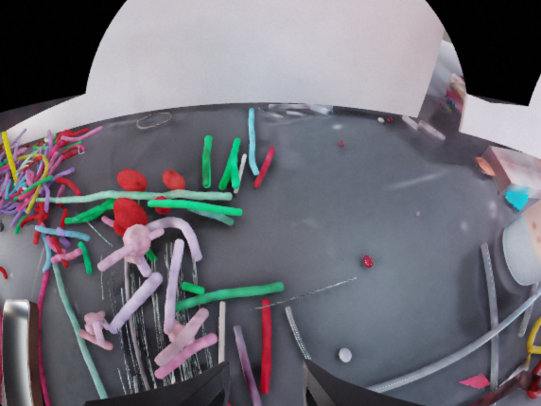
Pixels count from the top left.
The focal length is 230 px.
Prompt: how much to move the arm left or right and up or down so it lines up with point x=358, y=38
I need it in metres. Digits only. Use signs: + is right and up.
Response: [0.094, 0.264]

Prompt: Euclidean distance, fingertips → the short red pipe cleaner at pixel x=268, y=356? I need it in metres. Digits only.
Response: 0.049

Prompt: Based on the wrist camera, what up or down move of the end effector aligns it with point x=427, y=36? I need it in metres. Digits only. Count up as positive.
Response: 0.277

Prompt: Where does the phone at pixel x=32, y=308 sit, left or right, with respect to the gripper?
Response: left

Prompt: Give the sideways, vertical and forward/back distances from the fingertips to point x=86, y=190. I need it in metres. Digits only. Use signs: + is right and up and forward.
Response: [-0.218, 0.103, 0.114]

Prompt: Looking at the gripper, is point x=427, y=36 off to its left or its right?
Response: right

